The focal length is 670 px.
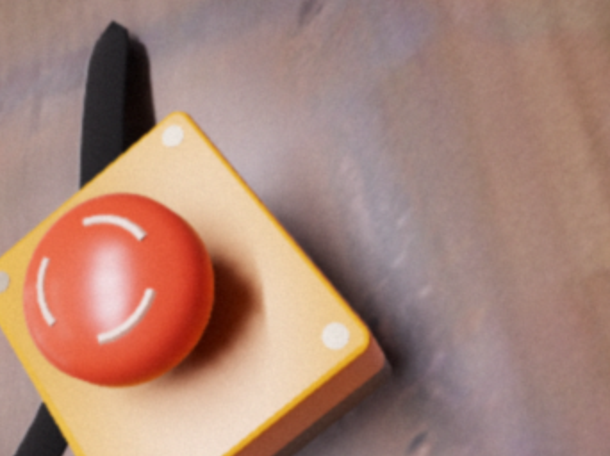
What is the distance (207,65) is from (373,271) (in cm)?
9.9

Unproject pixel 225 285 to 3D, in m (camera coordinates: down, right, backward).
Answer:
(0.013, -0.018, -0.151)

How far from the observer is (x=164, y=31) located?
257 mm

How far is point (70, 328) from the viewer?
124mm

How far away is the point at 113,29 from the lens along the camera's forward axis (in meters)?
0.253

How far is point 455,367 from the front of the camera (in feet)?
0.654

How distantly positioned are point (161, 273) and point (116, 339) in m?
0.015

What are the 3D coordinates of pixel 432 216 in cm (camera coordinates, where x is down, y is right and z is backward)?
(-0.3, 3.9, -21.5)

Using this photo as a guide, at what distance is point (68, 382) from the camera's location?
0.494 feet

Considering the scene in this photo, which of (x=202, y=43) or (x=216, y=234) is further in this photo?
(x=202, y=43)

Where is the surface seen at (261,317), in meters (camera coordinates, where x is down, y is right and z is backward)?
(0.020, -0.010, -0.147)

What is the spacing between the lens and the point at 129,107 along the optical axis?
0.249m

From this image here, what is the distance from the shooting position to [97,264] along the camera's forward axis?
0.413ft

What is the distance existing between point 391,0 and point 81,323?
0.168 m

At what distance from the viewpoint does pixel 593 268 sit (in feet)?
0.661

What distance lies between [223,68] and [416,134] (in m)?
0.074

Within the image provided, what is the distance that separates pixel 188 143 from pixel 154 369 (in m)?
0.061

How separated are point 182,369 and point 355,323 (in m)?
0.040

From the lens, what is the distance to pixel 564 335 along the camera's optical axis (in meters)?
0.197
